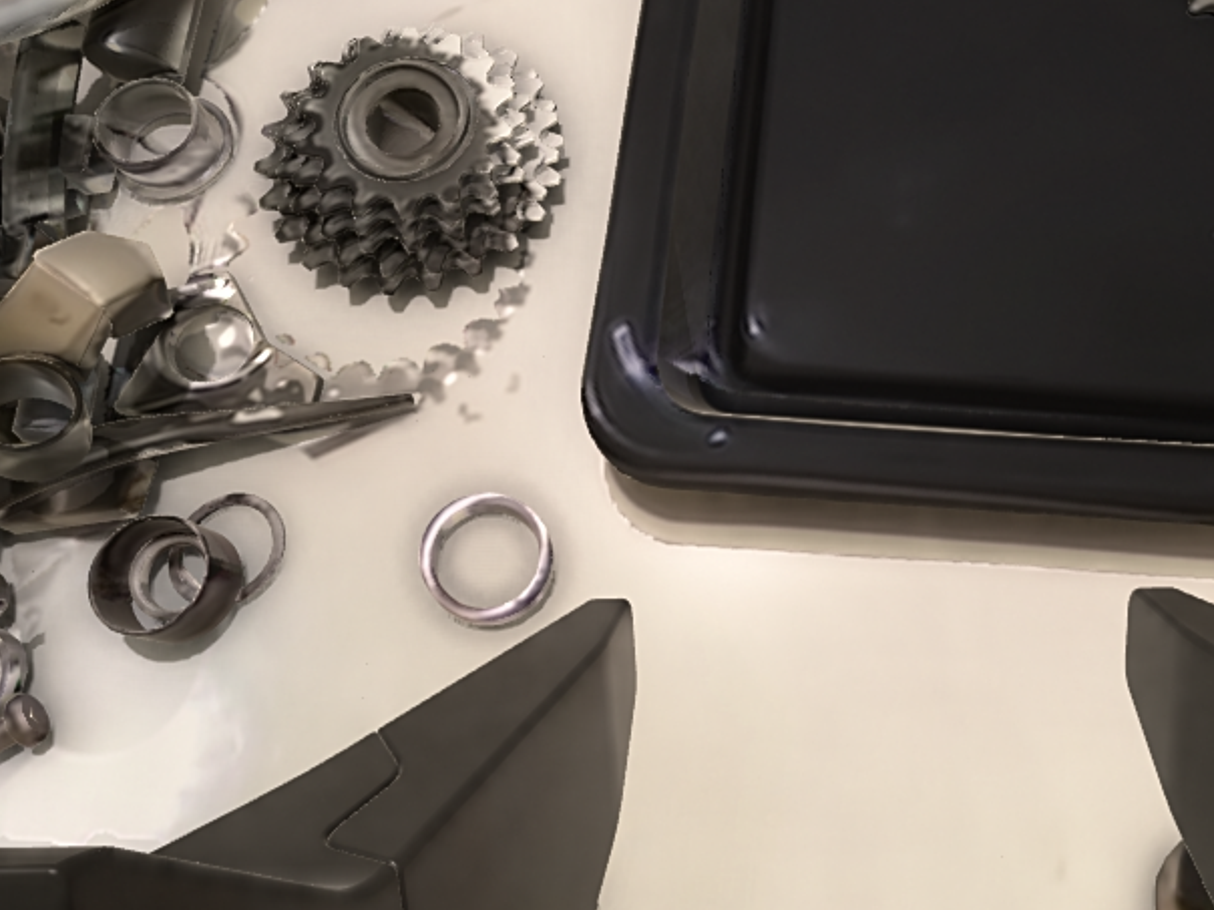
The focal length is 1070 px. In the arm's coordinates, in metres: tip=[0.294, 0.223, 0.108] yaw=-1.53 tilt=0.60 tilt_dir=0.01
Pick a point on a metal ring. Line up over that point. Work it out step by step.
Metal ring: pixel (459, 513)
Where the gripper would land: (816, 712)
Error right in the picture ≈ -0.099 m
Error up in the picture ≈ 0.055 m
Picture right, in the arm's axes = (cos(yaw), sin(yaw)) = (cos(-1.53), sin(-1.53)) = (0.041, -0.999)
Picture up, in the arm's axes = (-sin(yaw), cos(yaw)) = (0.999, 0.041)
Move = error right × picture right + error up × picture up = -0.099 × (0.041, -0.999) + 0.055 × (0.999, 0.041) = (0.051, 0.101) m
Goal = tip + move = (0.294, 0.223) + (0.051, 0.101) = (0.345, 0.324) m
Distance to move = √(0.051² + 0.101²) = 0.113 m
Lined up already (within 0.02 m)? 0.113 ≥ 0.02, so no
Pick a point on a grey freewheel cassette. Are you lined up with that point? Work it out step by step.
Grey freewheel cassette: pixel (461, 125)
Where the gripper would land: (816, 712)
Error right in the picture ≈ -0.100 m
Error up in the picture ≈ 0.164 m
Picture right, in the arm's axes = (cos(yaw), sin(yaw)) = (cos(-1.53), sin(-1.53)) = (0.041, -0.999)
Picture up, in the arm's axes = (-sin(yaw), cos(yaw)) = (0.999, 0.041)
Move = error right × picture right + error up × picture up = -0.100 × (0.041, -0.999) + 0.164 × (0.999, 0.041) = (0.160, 0.107) m
Goal = tip + move = (0.294, 0.223) + (0.160, 0.107) = (0.454, 0.330) m
Distance to move = √(0.160² + 0.107²) = 0.192 m
Lined up (within 0.02 m)? 0.192 ≥ 0.02, so no
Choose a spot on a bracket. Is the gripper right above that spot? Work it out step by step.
Bracket: pixel (31, 362)
Where the gripper would land: (816, 712)
Error right in the picture ≈ -0.195 m
Error up in the picture ≈ 0.084 m
Picture right, in the arm's axes = (cos(yaw), sin(yaw)) = (cos(-1.53), sin(-1.53)) = (0.041, -0.999)
Picture up, in the arm's axes = (-sin(yaw), cos(yaw)) = (0.999, 0.041)
Move = error right × picture right + error up × picture up = -0.195 × (0.041, -0.999) + 0.084 × (0.999, 0.041) = (0.076, 0.198) m
Goal = tip + move = (0.294, 0.223) + (0.076, 0.198) = (0.370, 0.421) m
Distance to move = √(0.076² + 0.198²) = 0.212 m
Lined up (within 0.02 m)? 0.212 ≥ 0.02, so no
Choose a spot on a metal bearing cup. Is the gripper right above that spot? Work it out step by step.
Metal bearing cup: pixel (183, 625)
Where the gripper would land: (816, 712)
Error right in the picture ≈ -0.167 m
Error up in the picture ≈ 0.024 m
Picture right, in the arm's axes = (cos(yaw), sin(yaw)) = (cos(-1.53), sin(-1.53)) = (0.041, -0.999)
Picture up, in the arm's axes = (-sin(yaw), cos(yaw)) = (0.999, 0.041)
Move = error right × picture right + error up × picture up = -0.167 × (0.041, -0.999) + 0.024 × (0.999, 0.041) = (0.017, 0.168) m
Goal = tip + move = (0.294, 0.223) + (0.017, 0.168) = (0.311, 0.391) m
Distance to move = √(0.017² + 0.168²) = 0.169 m
Lined up (within 0.02 m)? 0.169 ≥ 0.02, so no
